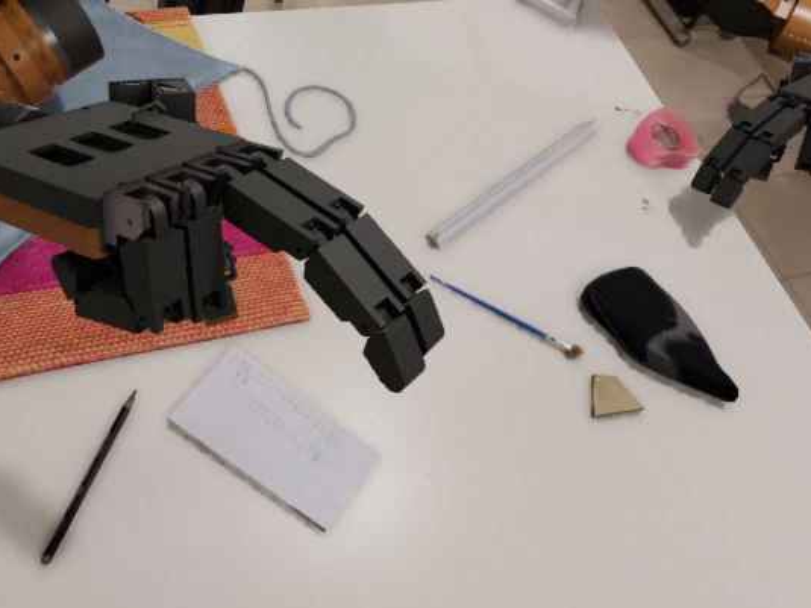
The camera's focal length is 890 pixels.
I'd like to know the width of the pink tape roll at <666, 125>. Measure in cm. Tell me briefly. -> Maybe 8.7 centimetres.
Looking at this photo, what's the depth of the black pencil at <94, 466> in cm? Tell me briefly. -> 78.7 centimetres.
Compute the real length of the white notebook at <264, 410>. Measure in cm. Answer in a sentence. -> My estimate is 17.7 centimetres.
